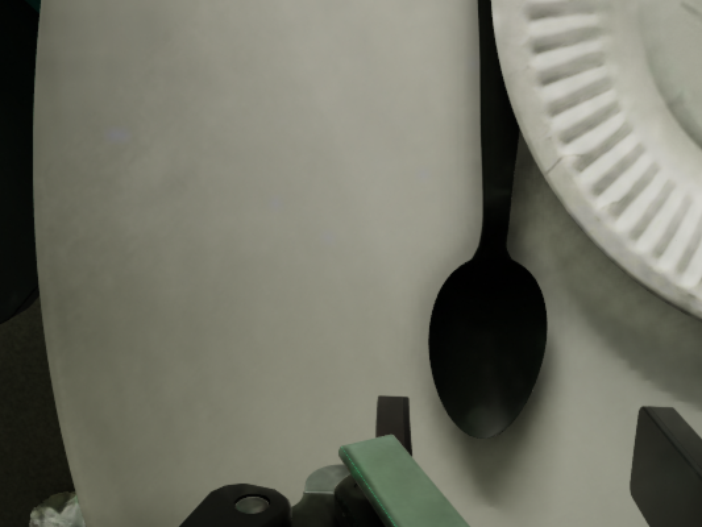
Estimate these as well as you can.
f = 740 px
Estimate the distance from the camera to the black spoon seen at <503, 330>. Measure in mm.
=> about 244 mm
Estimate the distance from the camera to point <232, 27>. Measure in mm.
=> about 230 mm
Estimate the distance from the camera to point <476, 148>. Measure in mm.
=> about 234 mm
